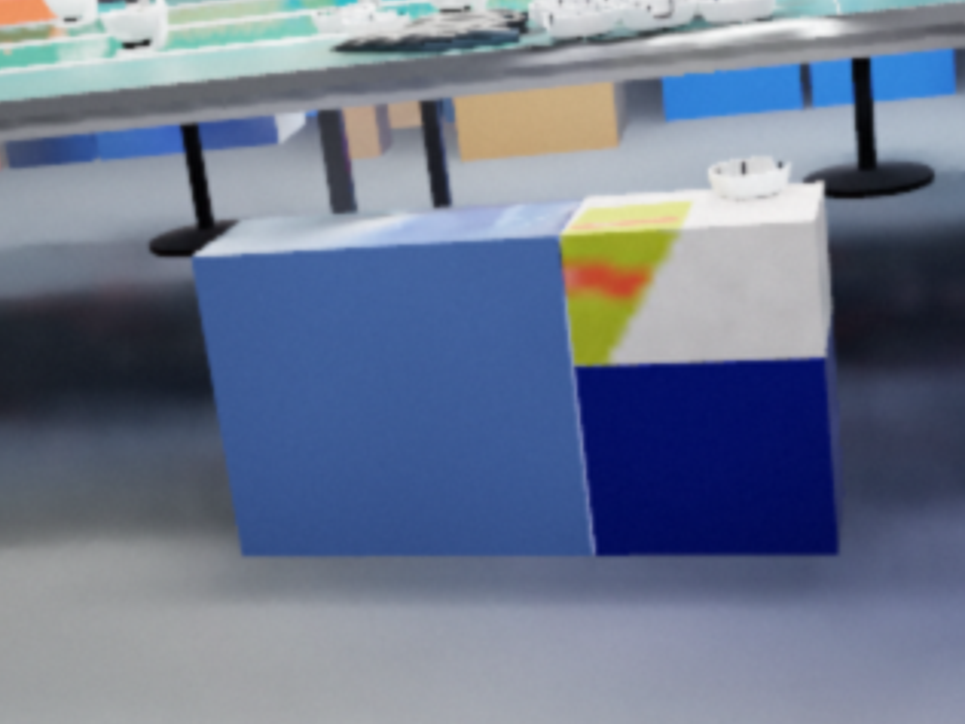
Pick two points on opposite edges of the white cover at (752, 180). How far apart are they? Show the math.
True size ≈ 11.1 cm
Edges: (711, 180), (787, 180)
Size in the image = 787 - 711 = 76 px
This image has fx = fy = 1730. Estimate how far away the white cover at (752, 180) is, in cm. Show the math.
Depth = focal length * true size / size in the image = 1730 * 11.1 / 76 = 252.7 cm
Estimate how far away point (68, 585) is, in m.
2.784
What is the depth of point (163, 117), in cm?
287.1
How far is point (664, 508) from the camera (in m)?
2.577
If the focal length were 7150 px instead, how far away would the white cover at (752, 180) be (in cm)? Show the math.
Depth = focal length * true size / size in the image = 7150 * 11.1 / 76 = 1044.3 cm
